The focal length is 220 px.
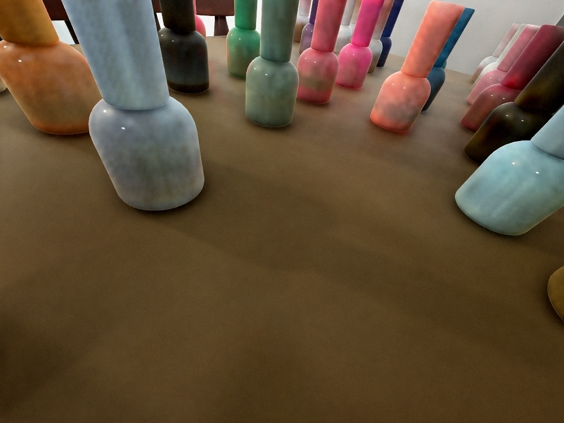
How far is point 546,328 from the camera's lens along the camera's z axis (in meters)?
0.068

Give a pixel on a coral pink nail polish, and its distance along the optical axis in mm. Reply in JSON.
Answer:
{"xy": [403, 96], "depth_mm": 140}

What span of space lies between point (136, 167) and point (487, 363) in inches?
4.27

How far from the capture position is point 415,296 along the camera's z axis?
0.069 m

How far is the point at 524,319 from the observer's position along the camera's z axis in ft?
0.226

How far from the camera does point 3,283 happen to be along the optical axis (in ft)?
0.183

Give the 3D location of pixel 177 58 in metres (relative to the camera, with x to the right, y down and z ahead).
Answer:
(-0.064, -0.093, 0.136)

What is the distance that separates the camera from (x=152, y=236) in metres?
0.071

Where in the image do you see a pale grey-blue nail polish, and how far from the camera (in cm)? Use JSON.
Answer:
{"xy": [153, 140], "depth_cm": 6.1}

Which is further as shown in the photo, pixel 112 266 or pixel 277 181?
pixel 277 181

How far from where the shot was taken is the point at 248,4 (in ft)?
0.532

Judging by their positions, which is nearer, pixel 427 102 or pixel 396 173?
pixel 396 173

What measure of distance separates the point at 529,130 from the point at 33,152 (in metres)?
0.233

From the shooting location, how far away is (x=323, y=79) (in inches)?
6.27

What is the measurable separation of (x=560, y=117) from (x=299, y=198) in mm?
92

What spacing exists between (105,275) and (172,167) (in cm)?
3.5

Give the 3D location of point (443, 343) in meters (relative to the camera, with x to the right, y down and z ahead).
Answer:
(0.044, 0.036, 0.061)

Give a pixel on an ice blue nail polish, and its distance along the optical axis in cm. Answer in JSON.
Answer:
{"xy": [526, 181], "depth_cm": 8.0}

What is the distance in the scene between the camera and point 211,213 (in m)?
0.081

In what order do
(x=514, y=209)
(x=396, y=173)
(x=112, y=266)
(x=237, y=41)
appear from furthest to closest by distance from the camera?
(x=237, y=41) > (x=396, y=173) > (x=514, y=209) > (x=112, y=266)
